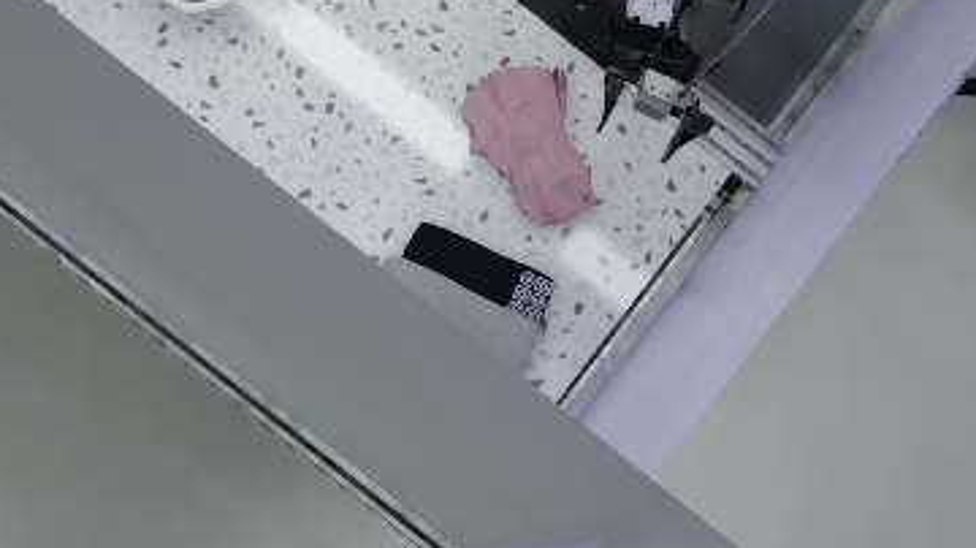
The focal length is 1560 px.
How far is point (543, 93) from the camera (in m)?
2.334
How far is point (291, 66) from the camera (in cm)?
236.2
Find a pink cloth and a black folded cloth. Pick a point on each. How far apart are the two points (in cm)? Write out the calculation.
Pink cloth: pixel (532, 126), depth ~ 232.3 cm
Black folded cloth: pixel (508, 291), depth ~ 231.0 cm
Difference in the image plane ~ 24.8 cm
Depth difference = 232.3 - 231.0 = 1.3 cm
Distance = sqrt(difference in the image plane**2 + depth difference**2) = sqrt(24.8**2 + 1.3**2) = 24.8 cm
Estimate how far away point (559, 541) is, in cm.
152.0
